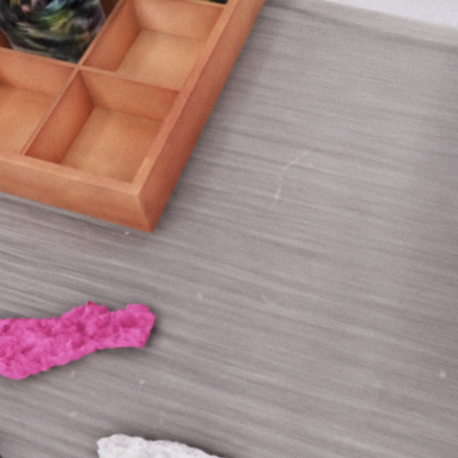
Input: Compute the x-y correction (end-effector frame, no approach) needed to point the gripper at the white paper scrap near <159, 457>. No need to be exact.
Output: Left 6 centimetres and down 17 centimetres
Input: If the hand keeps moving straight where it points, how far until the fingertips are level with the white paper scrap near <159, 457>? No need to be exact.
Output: 23 centimetres
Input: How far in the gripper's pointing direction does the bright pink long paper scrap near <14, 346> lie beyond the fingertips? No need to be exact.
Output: 29 centimetres
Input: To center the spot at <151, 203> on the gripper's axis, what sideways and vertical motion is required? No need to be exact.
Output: Left 8 centimetres and down 7 centimetres
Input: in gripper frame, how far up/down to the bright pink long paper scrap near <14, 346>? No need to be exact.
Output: Down 14 centimetres
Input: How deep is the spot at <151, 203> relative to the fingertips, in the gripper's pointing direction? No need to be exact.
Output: 34 centimetres
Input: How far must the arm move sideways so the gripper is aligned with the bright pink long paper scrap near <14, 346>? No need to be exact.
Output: Left 15 centimetres
